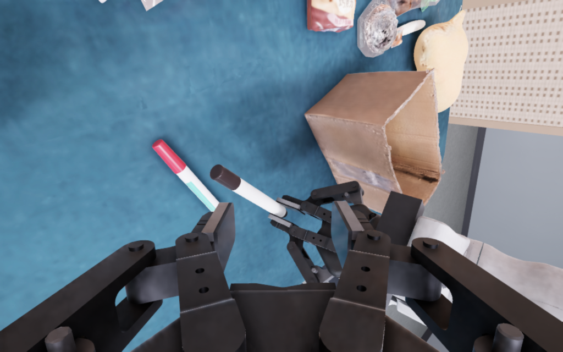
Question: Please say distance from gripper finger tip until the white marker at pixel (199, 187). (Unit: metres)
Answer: 0.253

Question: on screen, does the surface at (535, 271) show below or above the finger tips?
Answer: Below

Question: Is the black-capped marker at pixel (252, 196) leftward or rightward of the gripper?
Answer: left

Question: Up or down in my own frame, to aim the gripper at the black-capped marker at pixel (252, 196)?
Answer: down

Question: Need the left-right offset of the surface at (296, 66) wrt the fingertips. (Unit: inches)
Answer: right by 0.8

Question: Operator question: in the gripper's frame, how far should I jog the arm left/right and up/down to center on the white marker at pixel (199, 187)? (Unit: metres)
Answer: left by 0.109; down by 0.054

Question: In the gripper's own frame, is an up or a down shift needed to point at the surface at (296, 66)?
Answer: up

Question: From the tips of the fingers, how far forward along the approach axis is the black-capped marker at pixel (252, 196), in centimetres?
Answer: 16.6

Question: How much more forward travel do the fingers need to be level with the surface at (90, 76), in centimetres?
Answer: 16.5

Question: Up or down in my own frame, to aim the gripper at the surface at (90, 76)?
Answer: up

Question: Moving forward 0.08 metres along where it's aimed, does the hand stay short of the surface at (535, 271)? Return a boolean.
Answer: False

